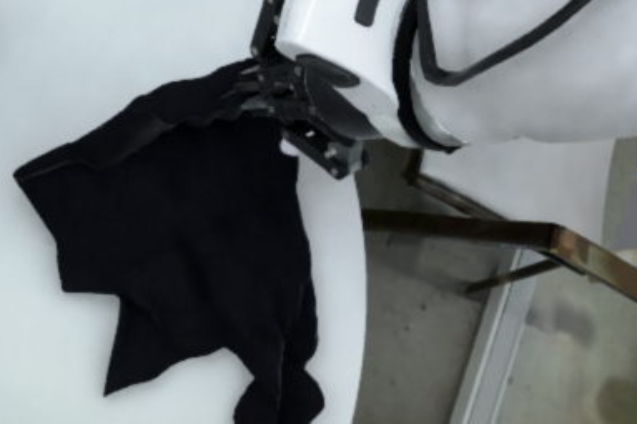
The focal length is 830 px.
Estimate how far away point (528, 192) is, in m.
1.289
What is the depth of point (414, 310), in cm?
164.5
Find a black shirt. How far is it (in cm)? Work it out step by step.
Pixel: (138, 198)
Edges: (58, 265), (307, 237)
Apparent size = √((307 - 58)² + (265 - 237)²) = 251 px
Actual size ≈ 21.2 cm
Depth = focal length · actual size / apparent size = 830 · 21.2 / 251 = 70.1 cm
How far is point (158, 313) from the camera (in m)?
0.662
